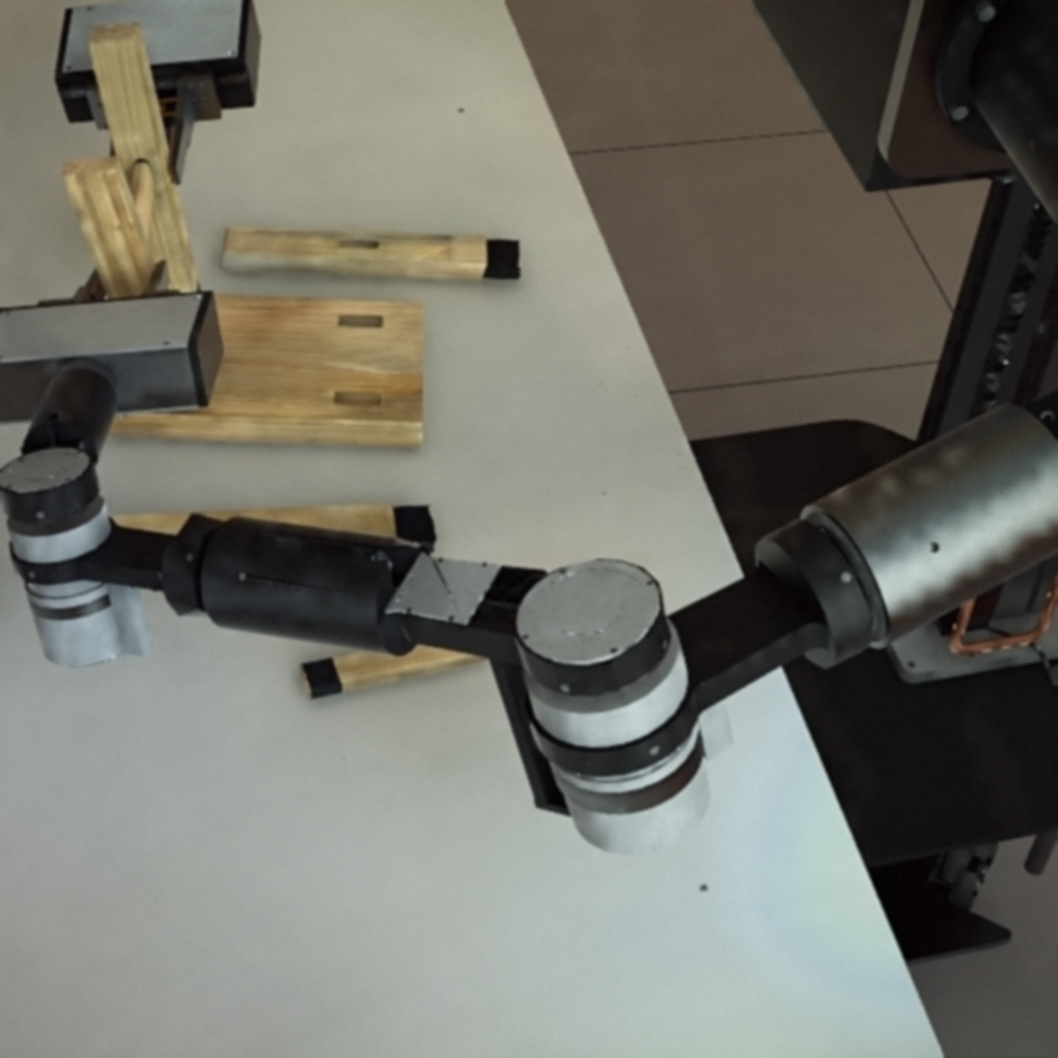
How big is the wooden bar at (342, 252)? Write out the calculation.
True span ≈ 23.3 cm
Opposite edges: (221, 248), (518, 259)
Span in pixels = √((518 − 221)² + (259 − 248)²) = 297 px
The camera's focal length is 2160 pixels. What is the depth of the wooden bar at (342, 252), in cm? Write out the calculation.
Depth = focal length × true span ÷ span in pixels = 2160 × 23.3 ÷ 297 = 169.5 cm
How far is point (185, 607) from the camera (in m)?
1.176
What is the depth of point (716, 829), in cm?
137.3
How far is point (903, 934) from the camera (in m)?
2.039
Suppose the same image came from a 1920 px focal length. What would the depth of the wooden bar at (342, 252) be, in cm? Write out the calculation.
Depth = focal length × true span ÷ span in pixels = 1920 × 23.3 ÷ 297 = 150.6 cm
